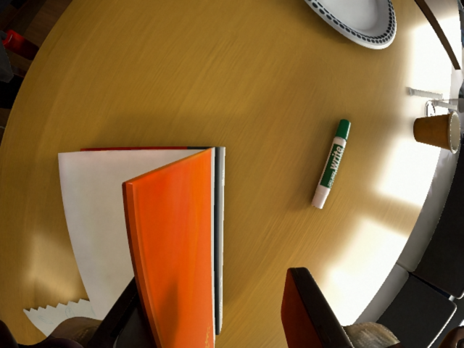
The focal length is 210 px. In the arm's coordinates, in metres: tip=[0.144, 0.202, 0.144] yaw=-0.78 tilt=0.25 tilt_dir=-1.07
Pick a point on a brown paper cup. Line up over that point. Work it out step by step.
Brown paper cup: pixel (443, 132)
Going straight down, the gripper lands at: (203, 222)
Error right in the image ≈ 0.407 m
Error up in the image ≈ 0.081 m
Image right, in the arm's axes = (cos(yaw), sin(yaw)) = (cos(-0.78), sin(-0.78)) = (0.711, -0.703)
Image up, in the arm's axes = (-sin(yaw), cos(yaw)) = (0.703, 0.711)
Move = error right × image right + error up × image up = 0.407 × (0.711, -0.703) + 0.081 × (0.703, 0.711) = (0.346, -0.229) m
New position = tip + move = (0.144, 0.202) + (0.346, -0.229) = (0.490, -0.027) m
Distance to move = √(0.346² + (-0.229)²) = 0.415 m
Lined up before moving (within 0.02 m)? 0.415 ≥ 0.02, so no
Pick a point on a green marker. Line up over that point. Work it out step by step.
Green marker: pixel (341, 141)
Going straight down, the gripper lands at: (203, 222)
Error right in the image ≈ 0.188 m
Error up in the image ≈ 0.048 m
Image right, in the arm's axes = (cos(yaw), sin(yaw)) = (cos(-0.78), sin(-0.78)) = (0.711, -0.703)
Image up, in the arm's axes = (-sin(yaw), cos(yaw)) = (0.703, 0.711)
Move = error right × image right + error up × image up = 0.188 × (0.711, -0.703) + 0.048 × (0.703, 0.711) = (0.167, -0.098) m
New position = tip + move = (0.144, 0.202) + (0.167, -0.098) = (0.311, 0.104) m
Distance to move = √(0.167² + (-0.098)²) = 0.194 m
Lined up before moving (within 0.02 m)? 0.194 ≥ 0.02, so no
